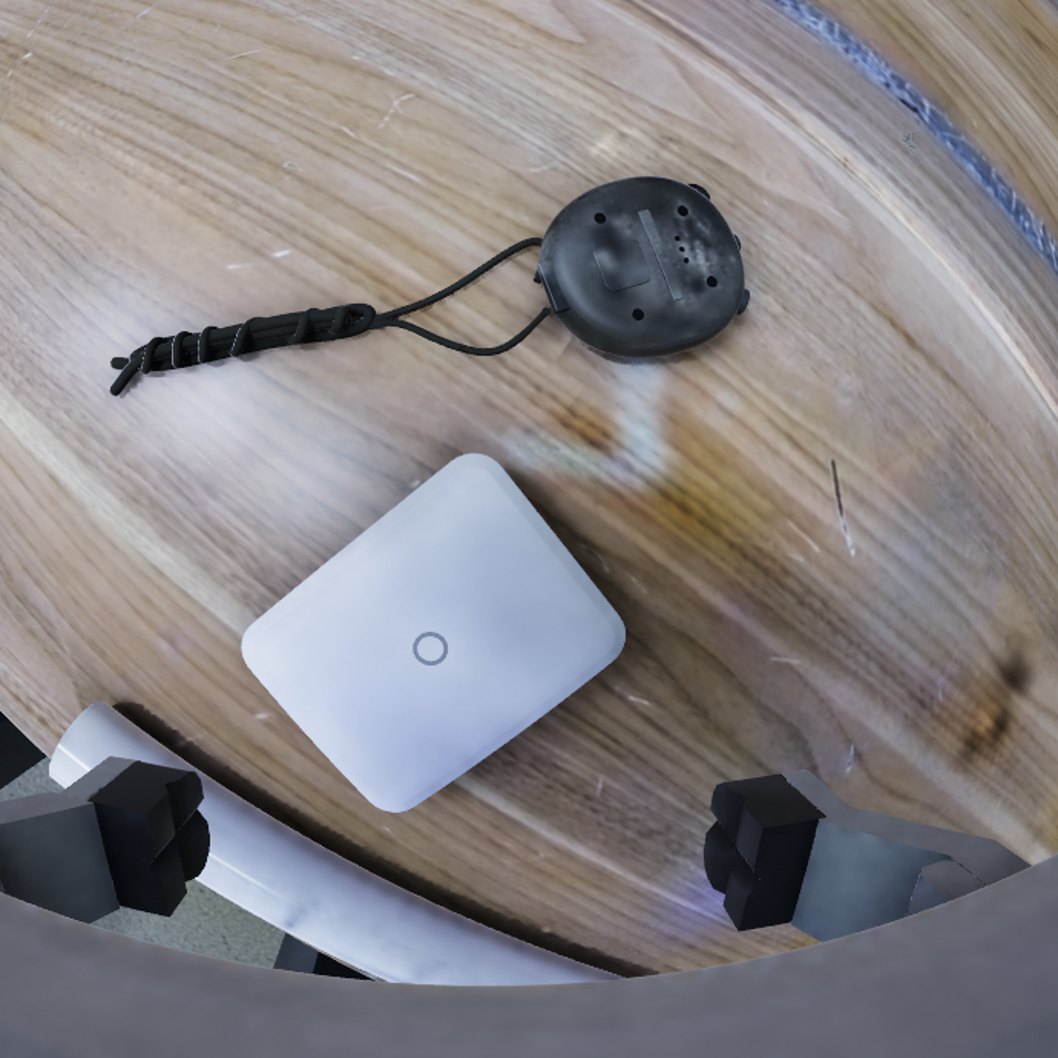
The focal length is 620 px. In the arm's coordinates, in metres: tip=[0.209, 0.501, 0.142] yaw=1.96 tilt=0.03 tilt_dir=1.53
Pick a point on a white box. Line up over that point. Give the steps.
White box: pixel (442, 643)
Spot straight below the gripper: (455, 654)
Gap right in the image: about -0.004 m
Gap up in the image: about 0.004 m
Image right, in the arm's axes = (cos(yaw), sin(yaw)) = (cos(1.96), sin(1.96)) = (-0.379, 0.925)
Image up, in the arm's axes = (-sin(yaw), cos(yaw)) = (-0.925, -0.379)
Move = gap right * image right + gap up * image up = -0.004 * (-0.379, 0.925) + 0.004 * (-0.925, -0.379) = (-0.002, -0.005) m
Target = tip + move = (0.209, 0.501) + (-0.002, -0.005) = (0.207, 0.496) m
Length of the move = sqrt((-0.002)^2 + (-0.005)^2) = 0.005 m
Lined up already (within 0.02 m)? 0.005 < 0.02, so yes
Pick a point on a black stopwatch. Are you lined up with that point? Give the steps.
Black stopwatch: pixel (597, 279)
Spot straight below the gripper: (455, 654)
Gap right in the image: about 0.043 m
Gap up in the image: about 0.114 m
Image right, in the arm's axes = (cos(yaw), sin(yaw)) = (cos(1.96), sin(1.96)) = (-0.379, 0.925)
Image up, in the arm's axes = (-sin(yaw), cos(yaw)) = (-0.925, -0.379)
Move = gap right * image right + gap up * image up = 0.043 * (-0.379, 0.925) + 0.114 * (-0.925, -0.379) = (-0.122, -0.003) m
Target = tip + move = (0.209, 0.501) + (-0.122, -0.003) = (0.087, 0.498) m
Length of the move = sqrt((-0.122)^2 + (-0.003)^2) = 0.122 m
Lined up (within 0.02 m)? 0.122 >= 0.02, so no
